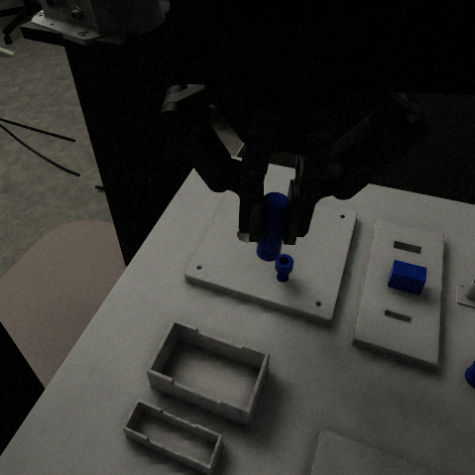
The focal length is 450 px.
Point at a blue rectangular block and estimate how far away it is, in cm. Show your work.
Pixel: (414, 282)
Edge pixels: (403, 291), (411, 263)
Size in the image = sqrt((411 - 403)**2 + (291 - 263)**2) = 29 px
Physical size ~ 2.0 cm
Depth = focal length * physical size / size in the image = 450 * 2.0 / 29 = 31.0 cm
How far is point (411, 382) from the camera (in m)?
0.27
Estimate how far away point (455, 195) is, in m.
0.40
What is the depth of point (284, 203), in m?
0.27
